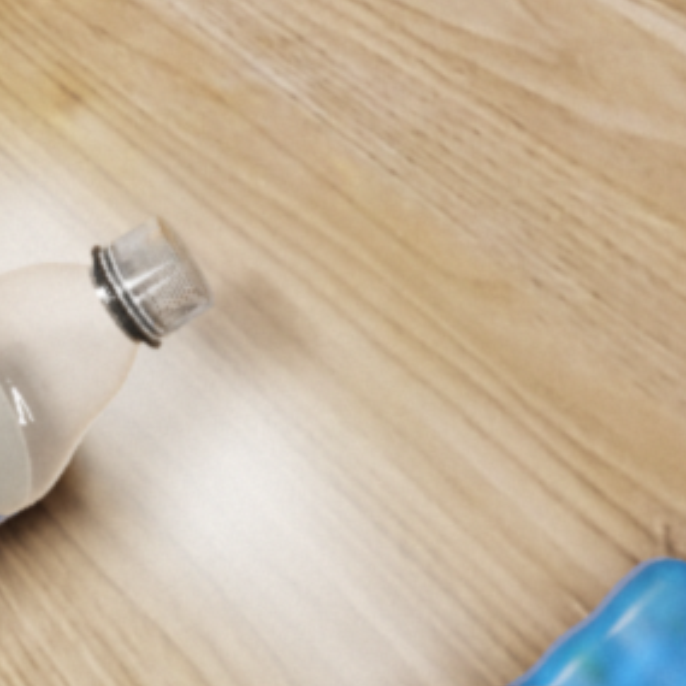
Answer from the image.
<question>Give me the depth of point <121, 612>. (in cm) Tell me briefly.</question>
<answer>Estimated at 26.9 centimeters.</answer>
<question>How far off is point <68, 485> from whoever took this picture? (in cm) Tell me briefly.</question>
<answer>27.8 centimeters from the camera.</answer>
<question>I'd like the distance from the camera to point <639, 297>. (in cm) Tell me briefly.</question>
<answer>26.2 centimeters or so.</answer>
<question>What's the distance from my viewpoint to point <251, 27>? (in cm) Answer in a sentence.</question>
<answer>I'd estimate 29.5 centimeters.</answer>
